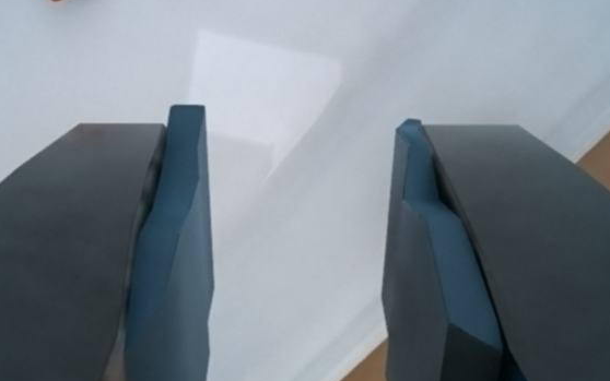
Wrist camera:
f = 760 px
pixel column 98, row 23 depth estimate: 0.144 meters.
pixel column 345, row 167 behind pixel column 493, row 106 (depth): 0.026 meters.
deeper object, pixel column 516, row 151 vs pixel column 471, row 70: Pixel column 471, row 70.
